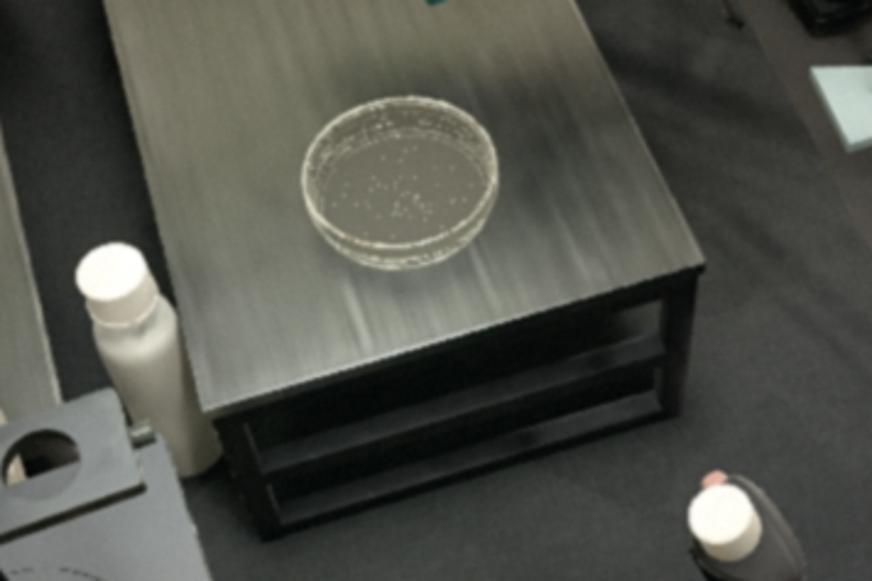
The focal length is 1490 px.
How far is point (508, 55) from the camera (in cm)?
83.5
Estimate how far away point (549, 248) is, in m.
0.76
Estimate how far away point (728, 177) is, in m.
0.97
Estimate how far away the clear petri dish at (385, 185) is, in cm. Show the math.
True size ≈ 10.0 cm
Edges: (306, 198), (497, 159)
Apparent size = √((497 - 306)² + (198 - 159)²) = 195 px
Depth = focal length × true size / apparent size = 1490 × 10.0 / 195 = 76.4 cm
